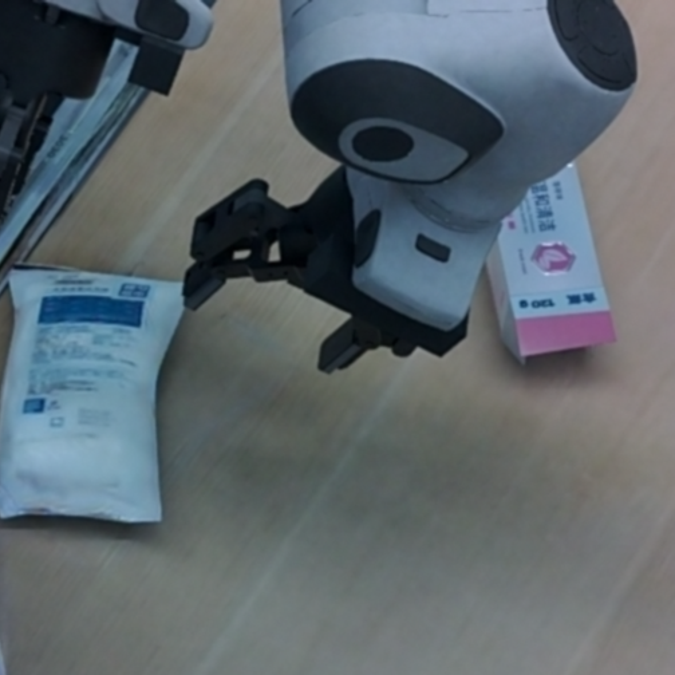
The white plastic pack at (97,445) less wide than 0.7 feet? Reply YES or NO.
YES
